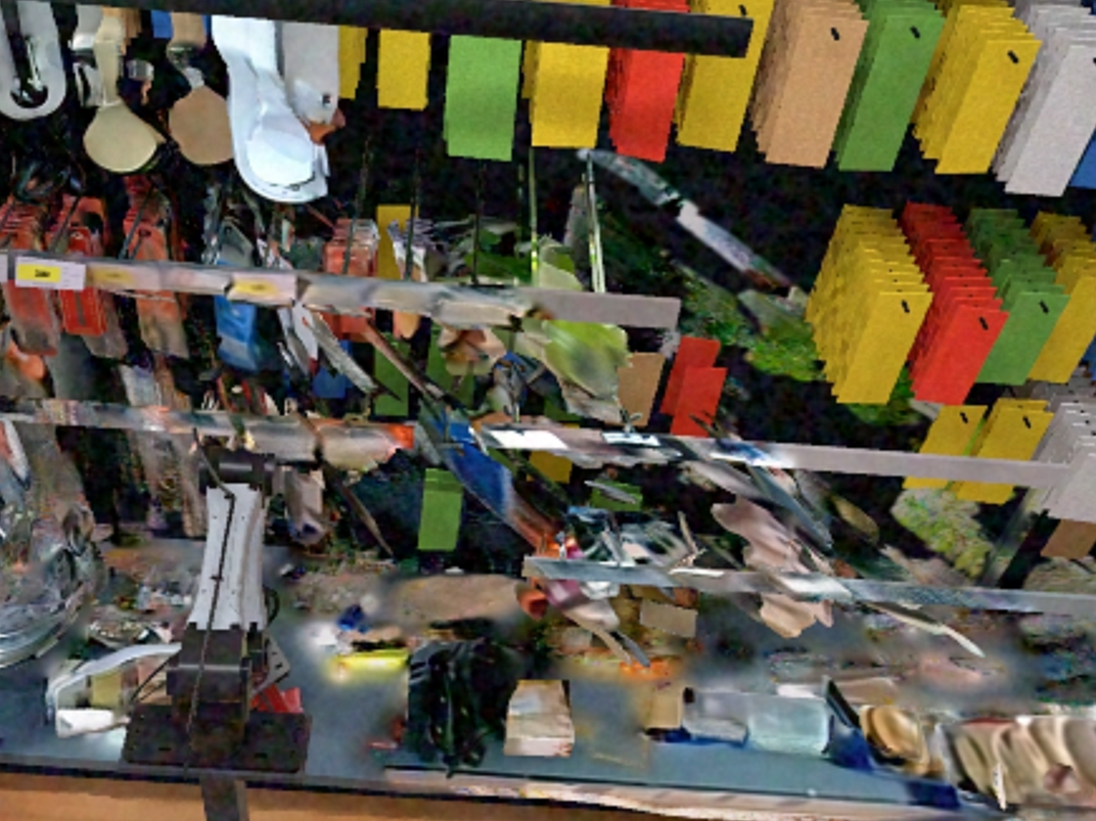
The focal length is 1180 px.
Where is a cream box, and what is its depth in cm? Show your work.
Pixel: (550, 708)
Endpoints: (539, 680), (539, 755)
Size in the image = 755 - 680 = 75 px
Actual size ≈ 11.1 cm
Distance = focal length × actual size / size in the image = 1180 × 11.1 / 75 = 174.6 cm
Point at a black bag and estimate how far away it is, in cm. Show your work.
Pixel: (444, 686)
Endpoints: (467, 752), (472, 642)
Size in the image = √((472 - 467)² + (752 - 642)²) = 110 px
Actual size ≈ 16.4 cm
Distance = focal length × actual size / size in the image = 1180 × 16.4 / 110 = 175.9 cm
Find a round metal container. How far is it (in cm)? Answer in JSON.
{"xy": [41, 585], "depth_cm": 199.6}
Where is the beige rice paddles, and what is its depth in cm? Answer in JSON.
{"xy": [117, 137], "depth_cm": 126.9}
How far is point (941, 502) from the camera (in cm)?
197.0
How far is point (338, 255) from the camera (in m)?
1.374
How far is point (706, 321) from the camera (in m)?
1.714
